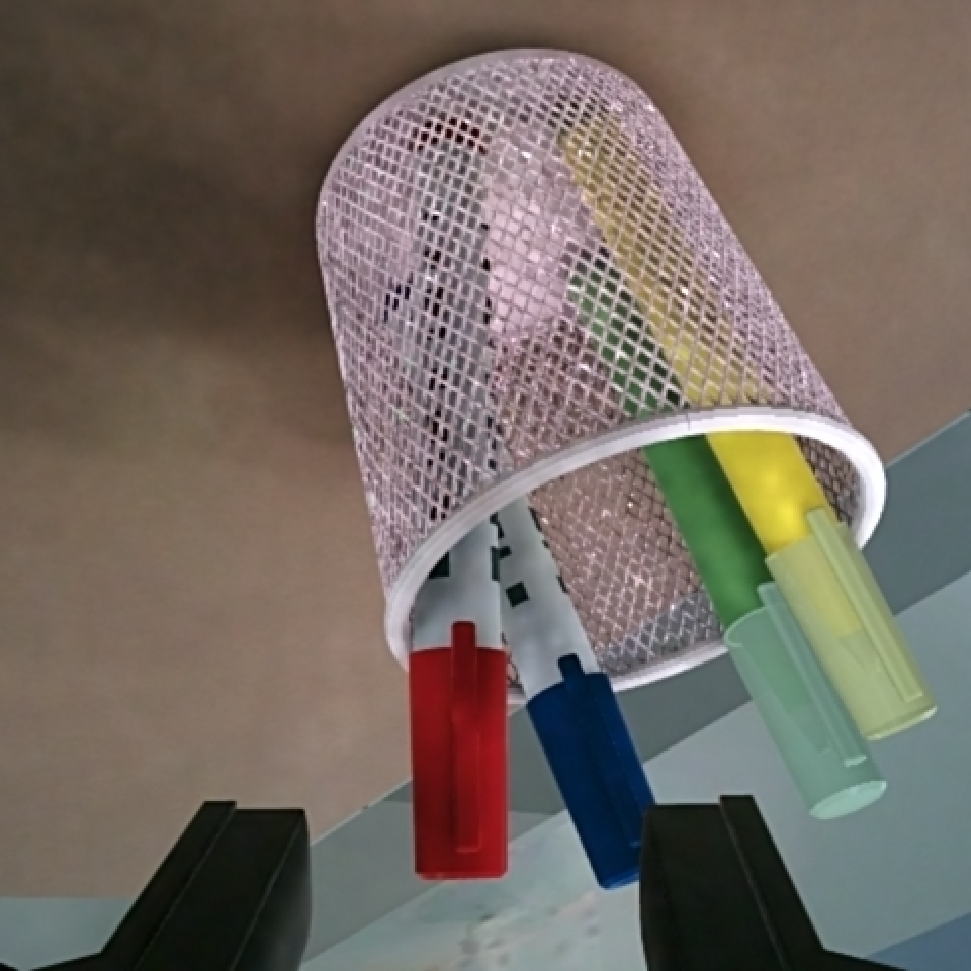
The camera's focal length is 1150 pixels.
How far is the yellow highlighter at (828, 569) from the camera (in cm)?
19.6
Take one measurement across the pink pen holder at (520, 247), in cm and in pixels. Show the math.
Physical span ≈ 7.7 cm
Opposite edges: (366, 496), (746, 254)
Apparent span = √((746 − 366)² + (496 − 254)²) = 451 px
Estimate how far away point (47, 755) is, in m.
0.407
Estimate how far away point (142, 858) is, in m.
0.507
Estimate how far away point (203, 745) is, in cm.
43.1
